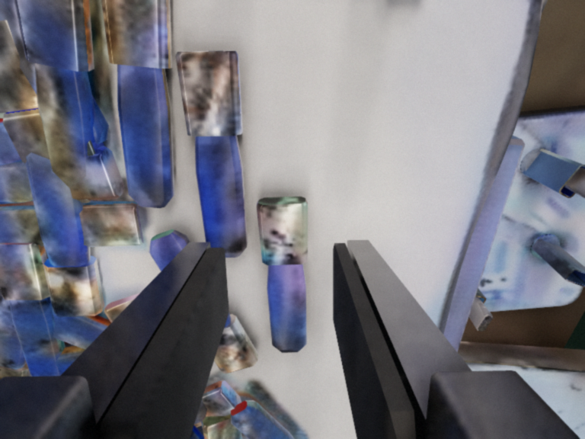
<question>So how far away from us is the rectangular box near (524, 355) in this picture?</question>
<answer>Roughly 31.0cm.</answer>
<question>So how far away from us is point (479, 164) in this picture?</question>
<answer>Roughly 9.8cm.</answer>
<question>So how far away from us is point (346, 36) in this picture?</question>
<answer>Roughly 8.3cm.</answer>
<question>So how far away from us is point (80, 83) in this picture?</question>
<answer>Roughly 8.0cm.</answer>
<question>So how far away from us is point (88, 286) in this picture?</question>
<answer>Roughly 10.6cm.</answer>
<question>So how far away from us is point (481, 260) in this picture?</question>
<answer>Roughly 12.9cm.</answer>
